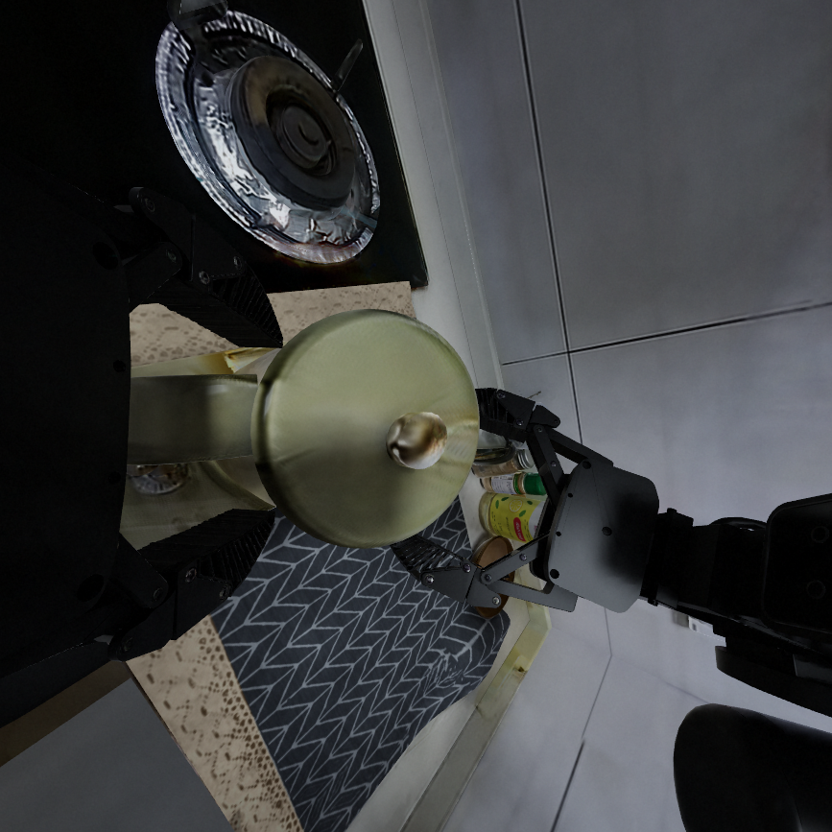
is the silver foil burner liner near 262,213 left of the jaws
yes
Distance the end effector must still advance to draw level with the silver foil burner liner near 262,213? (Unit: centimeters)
~11.0 centimeters
